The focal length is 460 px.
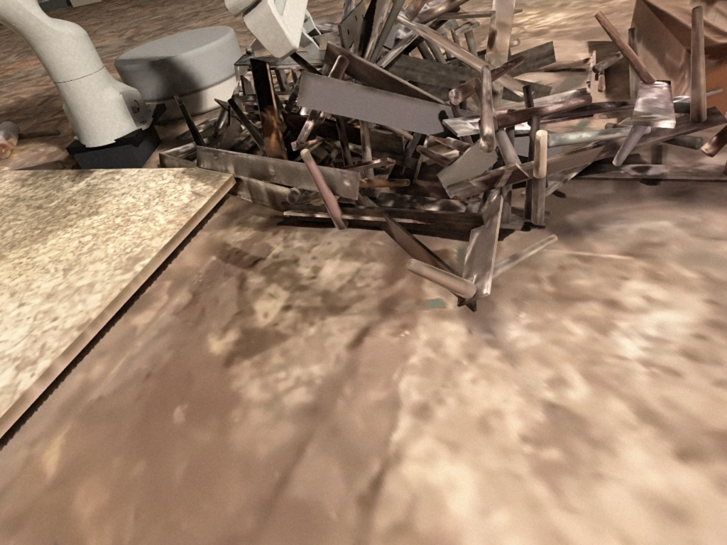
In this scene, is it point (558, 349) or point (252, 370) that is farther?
point (252, 370)

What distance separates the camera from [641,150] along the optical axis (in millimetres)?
737

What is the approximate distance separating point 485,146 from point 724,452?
38.2cm

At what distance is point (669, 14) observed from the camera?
2.904 ft

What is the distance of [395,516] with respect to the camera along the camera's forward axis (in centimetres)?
39.5

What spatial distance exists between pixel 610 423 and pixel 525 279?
0.202m

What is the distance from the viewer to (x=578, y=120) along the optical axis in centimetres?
85.6

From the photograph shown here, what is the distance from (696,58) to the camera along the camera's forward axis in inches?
22.03

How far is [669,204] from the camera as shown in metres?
0.629

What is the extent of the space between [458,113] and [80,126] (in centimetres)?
86.2

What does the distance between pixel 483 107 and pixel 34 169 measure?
1135 mm

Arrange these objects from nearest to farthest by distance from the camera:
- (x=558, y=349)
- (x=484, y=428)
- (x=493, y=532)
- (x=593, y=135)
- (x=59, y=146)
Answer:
(x=493, y=532) → (x=484, y=428) → (x=558, y=349) → (x=593, y=135) → (x=59, y=146)

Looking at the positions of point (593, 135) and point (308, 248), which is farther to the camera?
point (308, 248)

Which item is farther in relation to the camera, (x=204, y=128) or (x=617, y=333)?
(x=204, y=128)

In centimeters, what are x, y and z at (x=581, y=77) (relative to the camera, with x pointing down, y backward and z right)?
(-42.8, -101.2, 47.9)

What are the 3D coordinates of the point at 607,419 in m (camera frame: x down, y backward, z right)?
(0.135, -0.424, 0.224)

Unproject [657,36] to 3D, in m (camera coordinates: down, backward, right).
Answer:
(-0.451, -0.881, 0.561)

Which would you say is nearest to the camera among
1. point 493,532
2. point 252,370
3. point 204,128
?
point 493,532

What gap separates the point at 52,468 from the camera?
503 mm

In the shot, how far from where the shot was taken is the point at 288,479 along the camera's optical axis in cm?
44.1

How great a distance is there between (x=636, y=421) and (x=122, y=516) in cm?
49.3

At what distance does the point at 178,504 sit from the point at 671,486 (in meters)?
0.437

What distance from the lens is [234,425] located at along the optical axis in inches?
19.69
